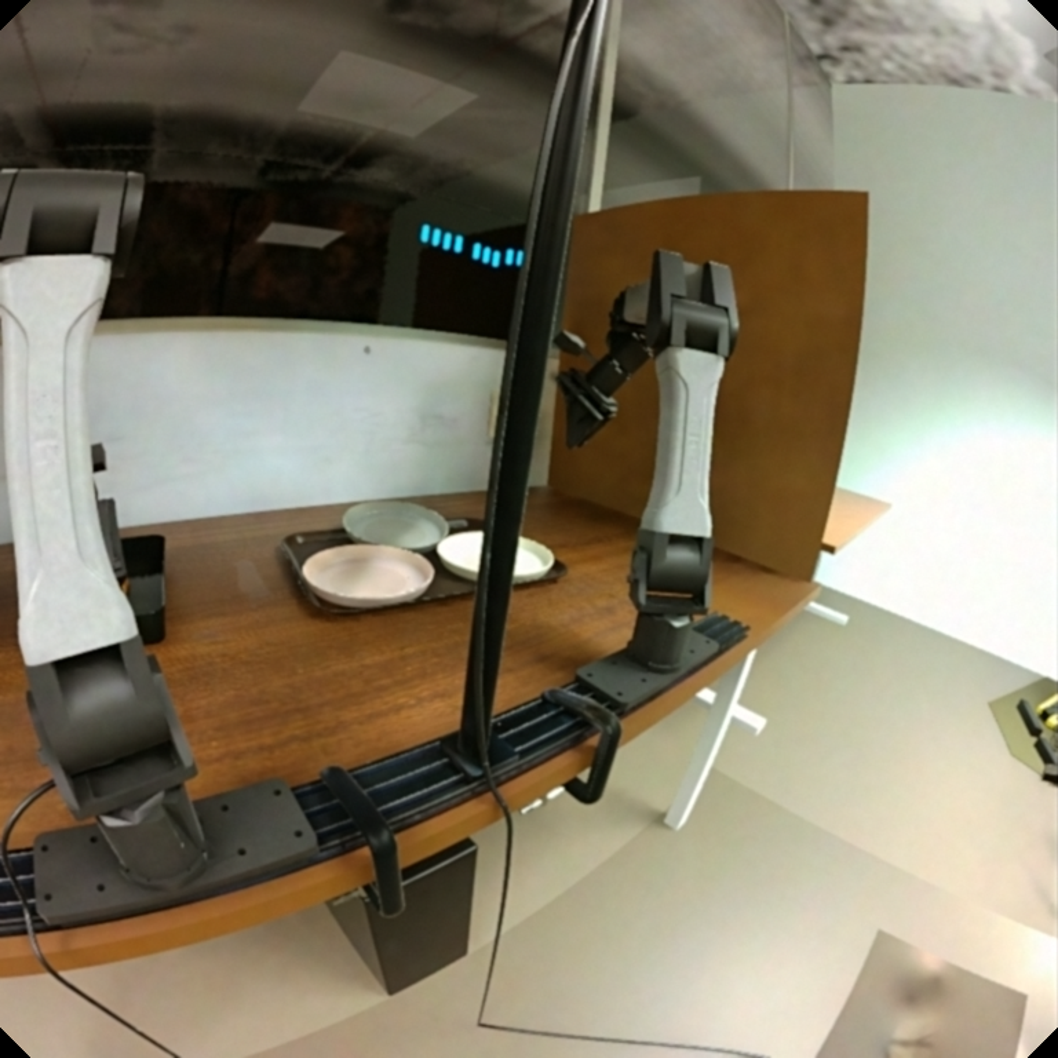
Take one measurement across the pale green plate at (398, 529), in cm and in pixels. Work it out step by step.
True size ≈ 18.7 cm
Opposite edges: (343, 517), (447, 534)
Size in the image = √((447 - 343)² + (534 - 517)²) = 105 px
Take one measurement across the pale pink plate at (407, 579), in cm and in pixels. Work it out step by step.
True size ≈ 18.3 cm
Opposite edges: (304, 576), (432, 576)
Size in the image = 432 - 304 = 128 px
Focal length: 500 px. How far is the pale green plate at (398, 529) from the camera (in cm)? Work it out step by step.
Distance from the camera = focal length × true size / size in the image = 500 × 18.7 / 105 = 89.0 cm
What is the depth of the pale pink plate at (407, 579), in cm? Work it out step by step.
Distance from the camera = focal length × true size / size in the image = 500 × 18.3 / 128 = 71.5 cm
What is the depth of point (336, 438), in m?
0.984
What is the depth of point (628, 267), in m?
1.097
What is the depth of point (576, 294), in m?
1.235
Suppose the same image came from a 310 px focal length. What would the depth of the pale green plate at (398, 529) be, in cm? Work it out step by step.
Distance from the camera = focal length × true size / size in the image = 310 × 18.7 / 105 = 55.2 cm
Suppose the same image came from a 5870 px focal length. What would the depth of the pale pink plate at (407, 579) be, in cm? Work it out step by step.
Distance from the camera = focal length × true size / size in the image = 5870 × 18.3 / 128 = 839.2 cm
